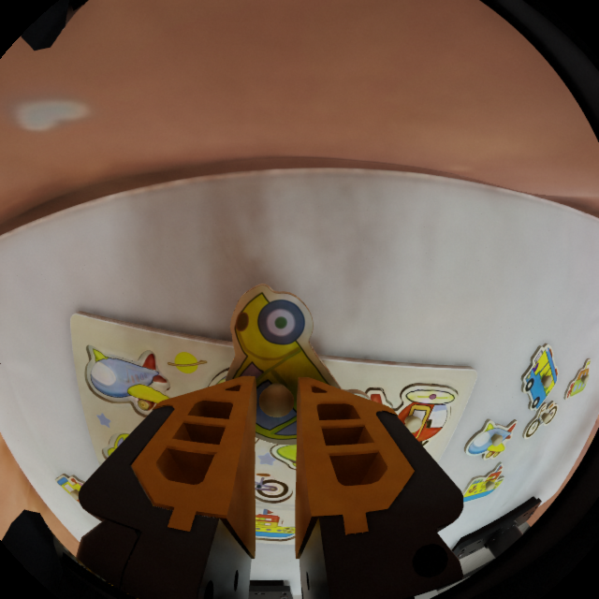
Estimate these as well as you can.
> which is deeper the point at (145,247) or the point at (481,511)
the point at (481,511)
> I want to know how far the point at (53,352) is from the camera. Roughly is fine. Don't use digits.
fourteen centimetres
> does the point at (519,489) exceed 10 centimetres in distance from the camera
yes
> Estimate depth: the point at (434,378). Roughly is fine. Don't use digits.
sixteen centimetres
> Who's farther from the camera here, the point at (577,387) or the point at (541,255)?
the point at (577,387)
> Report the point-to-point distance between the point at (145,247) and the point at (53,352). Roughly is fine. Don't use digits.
thirteen centimetres
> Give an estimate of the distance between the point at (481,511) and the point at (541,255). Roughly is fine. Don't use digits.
thirty-five centimetres
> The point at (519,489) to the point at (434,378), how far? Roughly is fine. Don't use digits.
thirty-six centimetres
